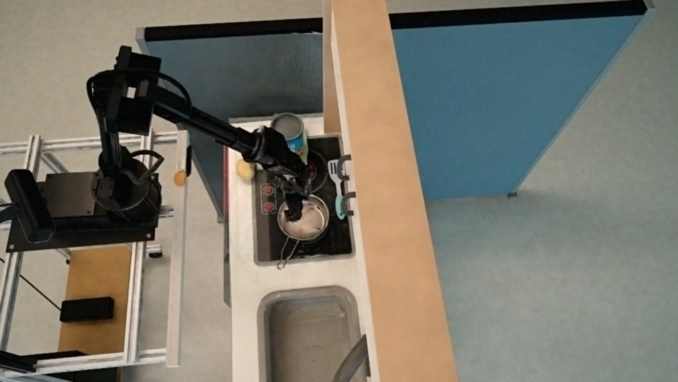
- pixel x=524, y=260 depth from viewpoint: 1.70 m
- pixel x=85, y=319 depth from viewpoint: 1.47 m
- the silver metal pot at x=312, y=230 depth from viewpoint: 1.00 m
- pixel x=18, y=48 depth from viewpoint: 2.04 m
